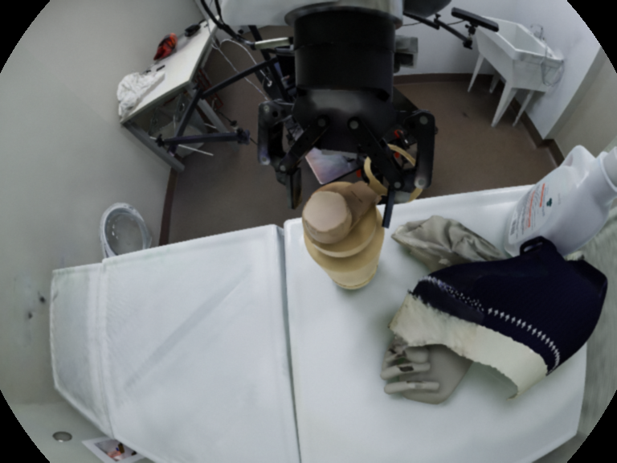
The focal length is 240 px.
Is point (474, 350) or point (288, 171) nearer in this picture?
point (288, 171)

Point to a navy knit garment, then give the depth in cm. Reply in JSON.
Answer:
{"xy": [531, 335], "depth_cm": 19.2}

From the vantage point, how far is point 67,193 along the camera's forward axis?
99.2 cm

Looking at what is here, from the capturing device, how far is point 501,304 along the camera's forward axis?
233mm

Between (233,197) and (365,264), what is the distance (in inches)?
74.51

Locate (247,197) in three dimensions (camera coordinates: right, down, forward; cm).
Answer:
(-50.3, -28.3, 192.7)

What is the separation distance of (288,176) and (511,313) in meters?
0.326

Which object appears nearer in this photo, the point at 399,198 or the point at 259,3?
the point at 259,3

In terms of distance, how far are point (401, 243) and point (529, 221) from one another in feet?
0.797

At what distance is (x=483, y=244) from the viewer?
1.143 feet

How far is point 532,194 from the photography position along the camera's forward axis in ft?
0.966

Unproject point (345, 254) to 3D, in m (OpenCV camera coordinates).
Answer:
(0.034, 0.021, 0.215)

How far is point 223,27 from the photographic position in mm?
181

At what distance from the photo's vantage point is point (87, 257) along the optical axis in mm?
1119

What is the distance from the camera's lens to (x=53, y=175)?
0.868m

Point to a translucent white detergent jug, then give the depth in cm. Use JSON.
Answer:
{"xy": [570, 223], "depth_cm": 18.3}

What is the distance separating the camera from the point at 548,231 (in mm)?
225

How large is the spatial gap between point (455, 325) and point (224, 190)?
6.740ft

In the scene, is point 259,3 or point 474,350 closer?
point 259,3
